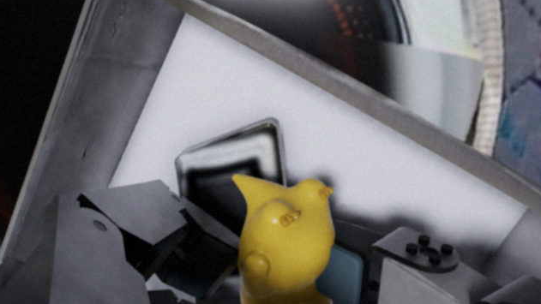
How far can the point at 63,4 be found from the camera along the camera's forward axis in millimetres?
224

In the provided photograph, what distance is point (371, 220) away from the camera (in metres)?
0.23

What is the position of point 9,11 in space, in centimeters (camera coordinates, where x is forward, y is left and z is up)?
(22.7, 12.1, 6.5)

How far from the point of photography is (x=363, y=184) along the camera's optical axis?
23.1 cm

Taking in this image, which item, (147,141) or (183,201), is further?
(147,141)

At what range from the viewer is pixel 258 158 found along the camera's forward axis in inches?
8.51

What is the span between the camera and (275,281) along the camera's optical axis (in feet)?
0.57

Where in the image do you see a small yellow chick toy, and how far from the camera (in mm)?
(275, 249), 170 mm

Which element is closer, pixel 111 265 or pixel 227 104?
pixel 111 265

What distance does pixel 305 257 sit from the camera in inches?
6.73

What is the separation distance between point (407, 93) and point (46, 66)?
16.8 cm

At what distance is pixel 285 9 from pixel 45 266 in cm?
15.6

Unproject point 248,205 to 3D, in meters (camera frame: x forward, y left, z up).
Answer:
(0.184, 0.008, -0.020)

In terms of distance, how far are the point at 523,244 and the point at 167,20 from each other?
181mm

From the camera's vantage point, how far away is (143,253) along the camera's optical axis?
0.13 metres

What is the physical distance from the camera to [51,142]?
175 mm

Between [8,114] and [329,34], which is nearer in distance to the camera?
[329,34]

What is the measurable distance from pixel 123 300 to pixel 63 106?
0.10 m
